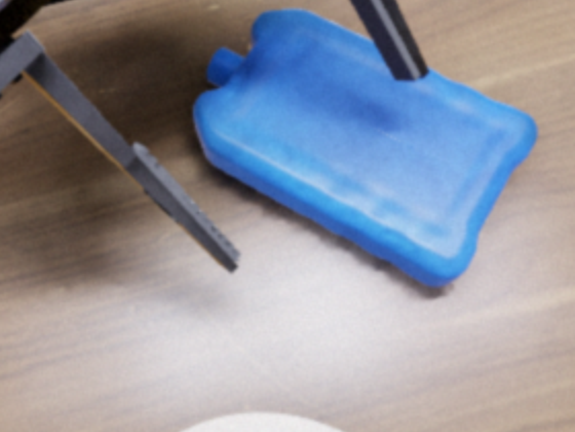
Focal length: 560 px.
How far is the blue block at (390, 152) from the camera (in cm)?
24.3
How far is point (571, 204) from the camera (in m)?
0.25
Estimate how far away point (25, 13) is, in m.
0.15
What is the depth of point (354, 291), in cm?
24.6
